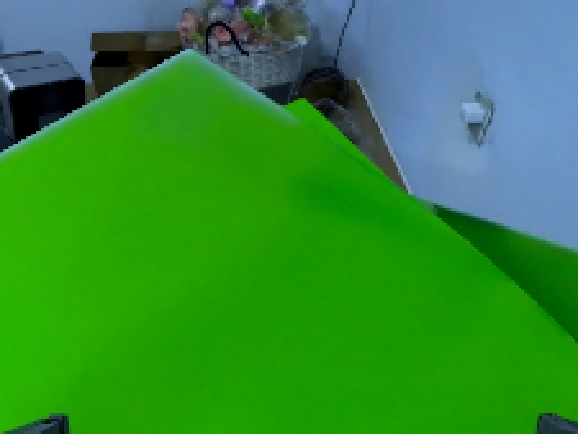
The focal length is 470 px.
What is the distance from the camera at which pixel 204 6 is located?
159.4 centimetres

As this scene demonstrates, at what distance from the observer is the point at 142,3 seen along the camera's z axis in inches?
69.91

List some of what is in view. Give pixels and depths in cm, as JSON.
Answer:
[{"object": "brown cardboard", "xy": [98, 42], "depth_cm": 179.8}]

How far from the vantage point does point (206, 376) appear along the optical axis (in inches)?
4.86

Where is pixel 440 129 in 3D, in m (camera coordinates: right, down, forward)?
(0.391, -0.219, 1.254)

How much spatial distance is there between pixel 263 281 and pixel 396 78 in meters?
1.550

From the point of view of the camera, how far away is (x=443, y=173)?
1.241 metres

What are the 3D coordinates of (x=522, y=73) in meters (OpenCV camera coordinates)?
(0.429, -0.259, 0.902)

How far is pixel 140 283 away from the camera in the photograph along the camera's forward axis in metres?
0.143

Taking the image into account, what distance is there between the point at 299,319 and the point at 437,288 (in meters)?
0.041

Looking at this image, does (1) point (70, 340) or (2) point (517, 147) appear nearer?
(1) point (70, 340)

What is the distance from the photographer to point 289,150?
0.582 ft

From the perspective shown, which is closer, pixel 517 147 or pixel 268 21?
pixel 517 147

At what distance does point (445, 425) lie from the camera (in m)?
0.116

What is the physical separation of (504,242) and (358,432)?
0.244 feet

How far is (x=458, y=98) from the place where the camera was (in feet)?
3.786

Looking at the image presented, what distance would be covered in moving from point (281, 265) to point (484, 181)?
0.991 m
